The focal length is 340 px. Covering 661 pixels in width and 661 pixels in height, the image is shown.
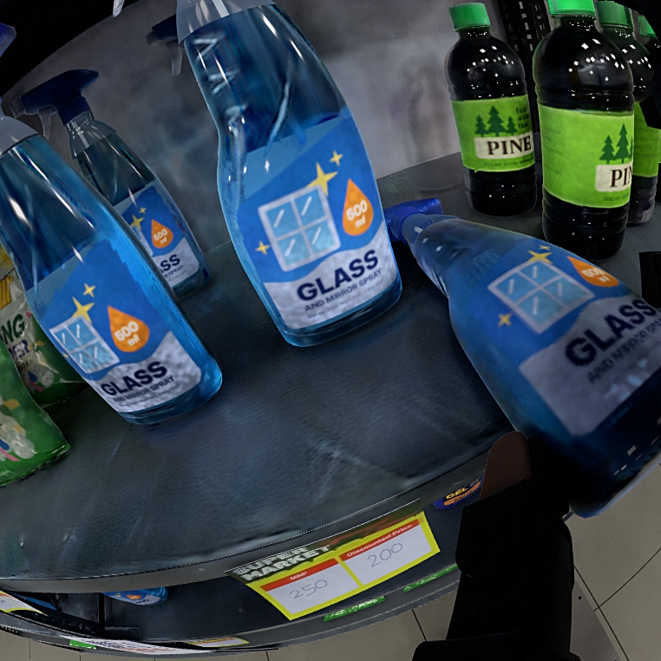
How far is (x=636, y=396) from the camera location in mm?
71

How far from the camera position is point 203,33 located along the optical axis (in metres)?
0.097

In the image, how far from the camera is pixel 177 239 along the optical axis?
30.3 cm

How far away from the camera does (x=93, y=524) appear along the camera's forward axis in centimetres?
15.2

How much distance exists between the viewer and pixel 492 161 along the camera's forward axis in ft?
0.755

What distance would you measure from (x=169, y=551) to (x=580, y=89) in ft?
1.093

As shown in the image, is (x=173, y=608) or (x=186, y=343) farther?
(x=173, y=608)

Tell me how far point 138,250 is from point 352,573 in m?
0.214

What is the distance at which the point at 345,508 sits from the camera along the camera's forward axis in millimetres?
132

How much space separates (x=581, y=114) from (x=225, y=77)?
19.2 centimetres

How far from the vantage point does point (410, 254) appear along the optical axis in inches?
10.38

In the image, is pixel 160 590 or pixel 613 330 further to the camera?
pixel 160 590

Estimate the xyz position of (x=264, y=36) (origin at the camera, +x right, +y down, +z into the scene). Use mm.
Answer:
(-28, -128, 105)

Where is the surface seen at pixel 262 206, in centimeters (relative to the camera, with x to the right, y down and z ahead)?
(-3.2, -5.8, 14.8)

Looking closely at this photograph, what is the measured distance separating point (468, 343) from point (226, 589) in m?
0.563

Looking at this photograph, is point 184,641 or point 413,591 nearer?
point 184,641

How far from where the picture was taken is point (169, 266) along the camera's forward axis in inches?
12.24

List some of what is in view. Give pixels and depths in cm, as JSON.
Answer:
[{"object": "spray bottle", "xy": [581, 350], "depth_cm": 9.2}, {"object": "washing powder bag", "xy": [11, 423], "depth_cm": 17.7}, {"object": "supermarket price tag", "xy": [310, 579], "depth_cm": 15.2}, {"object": "black bottle", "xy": [474, 81], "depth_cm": 18.9}]
